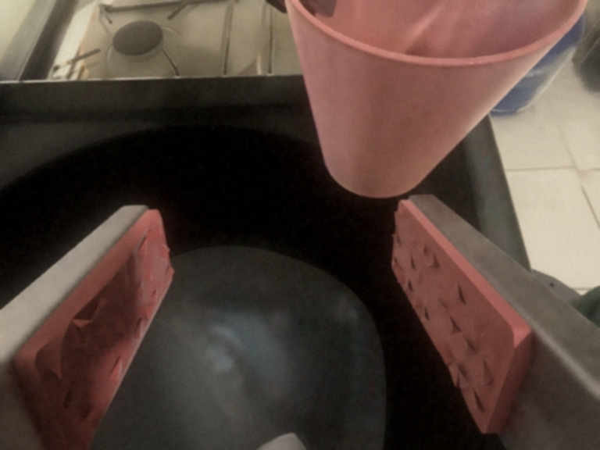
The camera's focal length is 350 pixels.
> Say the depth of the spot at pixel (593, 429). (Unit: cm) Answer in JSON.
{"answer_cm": 3.0}
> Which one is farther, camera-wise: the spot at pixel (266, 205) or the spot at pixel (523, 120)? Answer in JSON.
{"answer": "spot at pixel (523, 120)"}
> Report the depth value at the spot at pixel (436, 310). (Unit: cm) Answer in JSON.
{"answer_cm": 5.5}
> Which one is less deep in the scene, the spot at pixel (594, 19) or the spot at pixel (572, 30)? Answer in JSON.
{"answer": "spot at pixel (572, 30)"}
